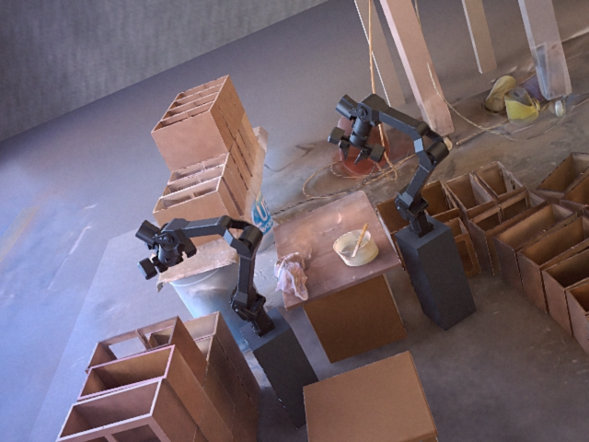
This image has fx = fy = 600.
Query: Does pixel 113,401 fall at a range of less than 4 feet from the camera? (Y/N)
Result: N
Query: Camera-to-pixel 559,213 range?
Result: Approximately 7.1 feet
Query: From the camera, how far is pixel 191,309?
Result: Approximately 7.8 feet
